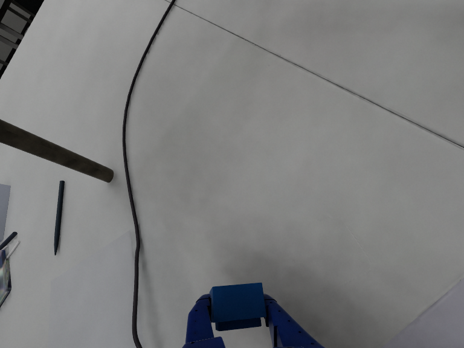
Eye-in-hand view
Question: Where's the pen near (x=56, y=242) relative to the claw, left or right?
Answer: Left

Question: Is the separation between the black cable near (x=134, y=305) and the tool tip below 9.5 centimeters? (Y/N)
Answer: N

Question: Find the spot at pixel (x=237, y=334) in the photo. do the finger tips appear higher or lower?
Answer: Higher

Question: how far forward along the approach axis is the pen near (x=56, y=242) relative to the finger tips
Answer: 9.7 inches

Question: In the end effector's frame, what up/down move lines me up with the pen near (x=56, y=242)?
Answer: 2.2 inches down

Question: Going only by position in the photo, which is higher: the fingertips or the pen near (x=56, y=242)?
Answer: The pen near (x=56, y=242)

